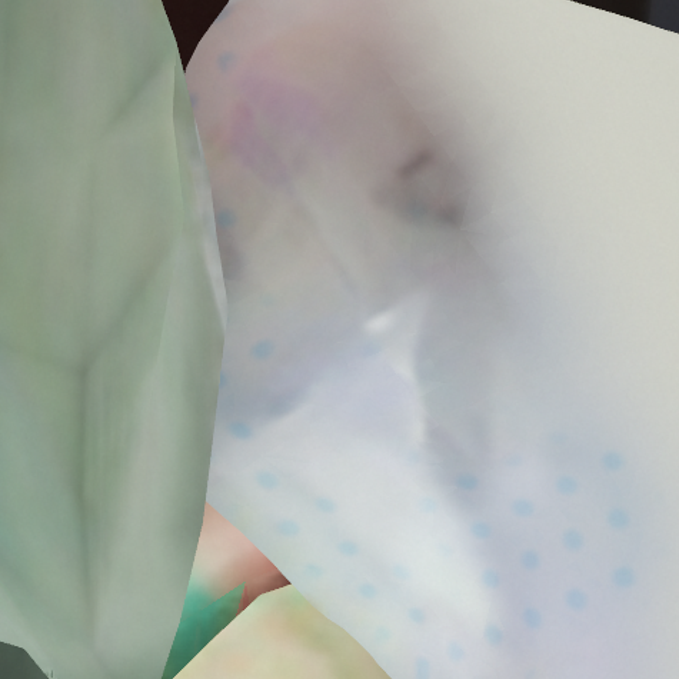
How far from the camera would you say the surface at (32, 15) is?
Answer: About 93.7 cm.
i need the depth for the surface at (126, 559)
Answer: About 91.8 cm.
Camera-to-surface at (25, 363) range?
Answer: About 93.5 cm.
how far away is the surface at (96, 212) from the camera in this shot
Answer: About 93.7 cm.
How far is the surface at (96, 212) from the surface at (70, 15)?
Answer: About 3.6 cm.
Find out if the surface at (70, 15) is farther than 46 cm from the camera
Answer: Yes.
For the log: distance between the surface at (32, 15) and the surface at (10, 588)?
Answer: About 10.6 cm.
